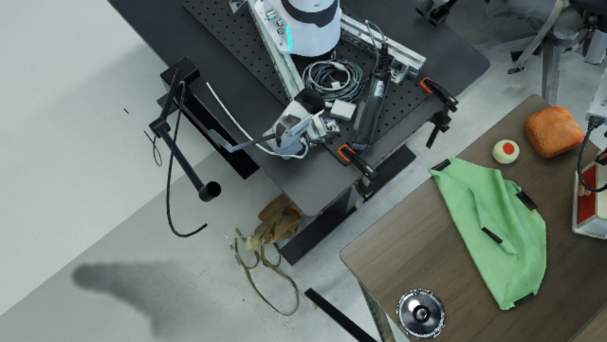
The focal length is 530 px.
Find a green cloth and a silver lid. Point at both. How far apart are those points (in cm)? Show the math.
Green cloth: at (482, 210), depth ≈ 114.2 cm
Silver lid: at (425, 318), depth ≈ 106.1 cm
Gap in the image plane ≈ 25.5 cm
Depth gap = 114.2 − 106.1 = 8.1 cm
Distance = √(gap in the image plane² + depth gap²) = √(25.5² + 8.1²) = 26.8 cm
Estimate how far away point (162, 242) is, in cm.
183.5
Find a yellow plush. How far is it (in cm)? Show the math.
Location: (502, 148)
Opposite edges: (492, 151), (519, 151)
Size in pixels = 519 − 492 = 27 px
True size ≈ 5.9 cm
Distance = focal length × true size / size in pixels = 530 × 5.9 / 27 = 115.8 cm
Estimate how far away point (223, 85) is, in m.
1.263
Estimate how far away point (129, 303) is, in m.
1.754
